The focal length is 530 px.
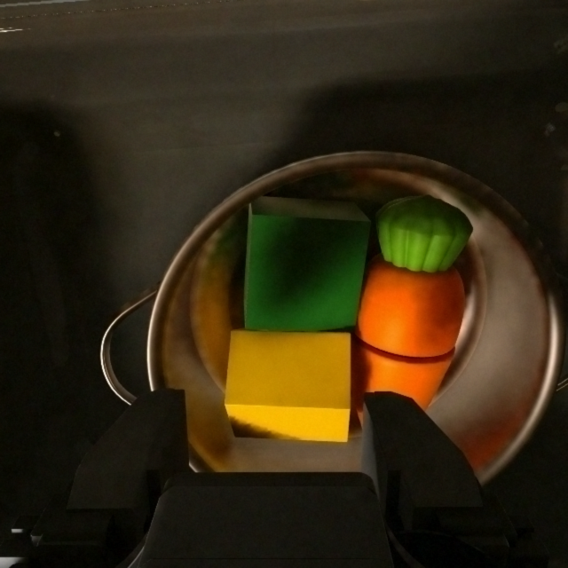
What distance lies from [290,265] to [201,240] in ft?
0.114

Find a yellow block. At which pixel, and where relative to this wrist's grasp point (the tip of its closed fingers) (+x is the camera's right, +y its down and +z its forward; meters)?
(314,391), offset (0.012, -0.004, 0.028)

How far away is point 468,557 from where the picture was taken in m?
0.084

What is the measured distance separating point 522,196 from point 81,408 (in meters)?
0.187

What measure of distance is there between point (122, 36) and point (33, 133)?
2.91 inches

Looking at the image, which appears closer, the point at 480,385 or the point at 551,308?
the point at 551,308

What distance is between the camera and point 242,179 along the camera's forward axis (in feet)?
0.620

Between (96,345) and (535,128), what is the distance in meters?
0.180

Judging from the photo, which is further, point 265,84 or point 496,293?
point 496,293

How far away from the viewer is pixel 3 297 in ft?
0.576

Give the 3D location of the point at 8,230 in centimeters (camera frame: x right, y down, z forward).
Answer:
(-9.2, -1.8, 17.8)

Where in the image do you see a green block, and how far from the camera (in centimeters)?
(290, 240), 16.3 centimeters

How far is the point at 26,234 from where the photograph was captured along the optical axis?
18.4cm

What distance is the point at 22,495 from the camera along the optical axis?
18.2cm

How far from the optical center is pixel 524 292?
0.164 metres

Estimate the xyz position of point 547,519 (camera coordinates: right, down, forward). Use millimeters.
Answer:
(91, 82, 184)

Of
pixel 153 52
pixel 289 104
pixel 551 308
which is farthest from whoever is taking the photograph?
pixel 289 104

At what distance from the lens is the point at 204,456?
0.546ft

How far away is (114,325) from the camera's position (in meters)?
0.160
